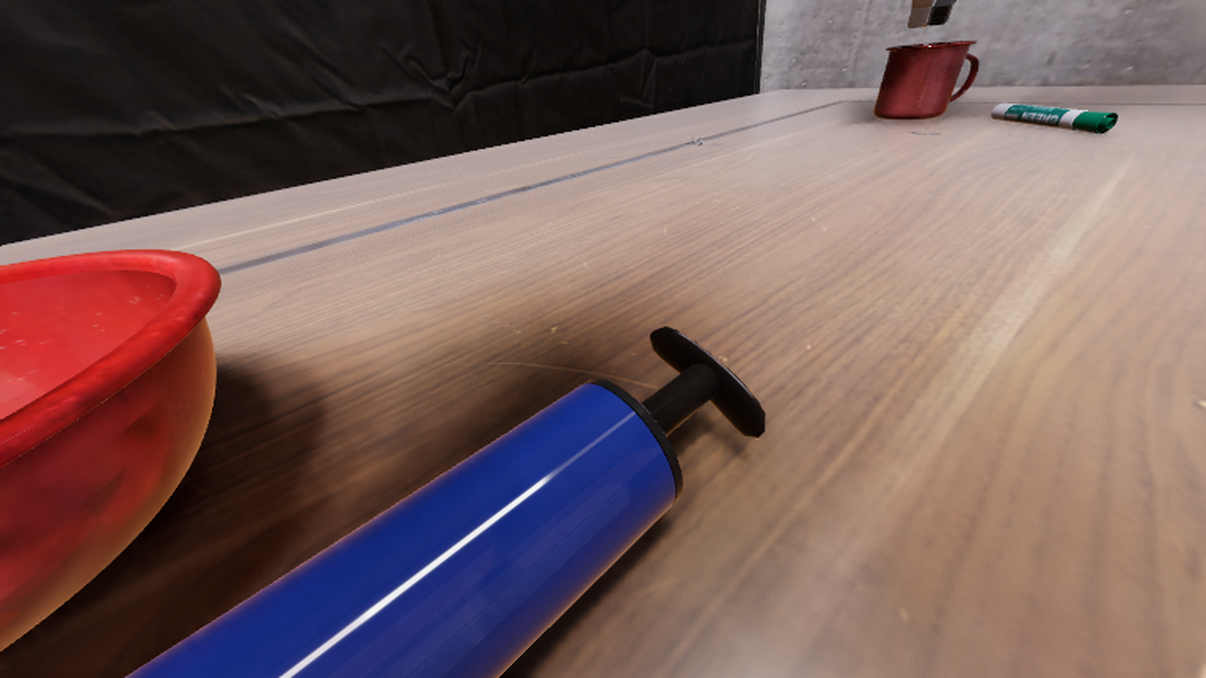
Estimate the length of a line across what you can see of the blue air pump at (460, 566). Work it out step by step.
Physical size ~ 3.3 cm
Opposite edges: (412, 492), (519, 656)
Size in the image = sqrt((519 - 412)**2 + (656 - 492)**2) = 196 px
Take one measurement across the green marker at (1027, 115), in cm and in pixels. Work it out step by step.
Physical size ~ 8.7 cm
Opposite edges: (992, 112), (1073, 119)
Size in the image = sqrt((1073 - 992)**2 + (119 - 112)**2) = 81 px
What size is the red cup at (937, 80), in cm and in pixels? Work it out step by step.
Physical size ~ 11.8 cm
Opposite edges: (882, 80), (975, 80)
Size in the image = 975 - 882 = 93 px
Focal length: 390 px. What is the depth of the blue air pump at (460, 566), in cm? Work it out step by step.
Distance = focal length * physical size / size in the image = 390 * 3.3 / 196 = 6.6 cm
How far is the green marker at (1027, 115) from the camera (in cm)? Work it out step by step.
Distance = focal length * physical size / size in the image = 390 * 8.7 / 81 = 41.9 cm
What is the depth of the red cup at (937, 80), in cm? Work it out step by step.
Distance = focal length * physical size / size in the image = 390 * 11.8 / 93 = 49.5 cm
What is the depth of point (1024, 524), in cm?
9.2
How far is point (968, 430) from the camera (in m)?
0.115
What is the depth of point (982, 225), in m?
0.231
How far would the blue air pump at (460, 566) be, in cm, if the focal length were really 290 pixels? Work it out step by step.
Distance = focal length * physical size / size in the image = 290 * 3.3 / 196 = 4.9 cm
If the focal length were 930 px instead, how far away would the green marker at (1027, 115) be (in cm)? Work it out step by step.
Distance = focal length * physical size / size in the image = 930 * 8.7 / 81 = 99.9 cm
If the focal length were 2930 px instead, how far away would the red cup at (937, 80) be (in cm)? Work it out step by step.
Distance = focal length * physical size / size in the image = 2930 * 11.8 / 93 = 371.8 cm
